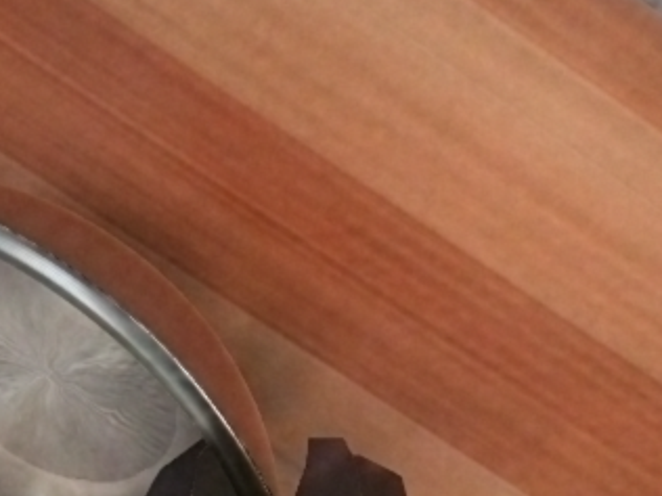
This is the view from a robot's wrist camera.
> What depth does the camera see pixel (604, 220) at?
141 mm
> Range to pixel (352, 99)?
140 mm
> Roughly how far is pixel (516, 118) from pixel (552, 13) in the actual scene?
14 mm
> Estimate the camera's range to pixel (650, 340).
149 mm
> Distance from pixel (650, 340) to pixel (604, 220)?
19 mm
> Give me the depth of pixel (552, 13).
128 mm
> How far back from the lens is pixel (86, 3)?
143 mm
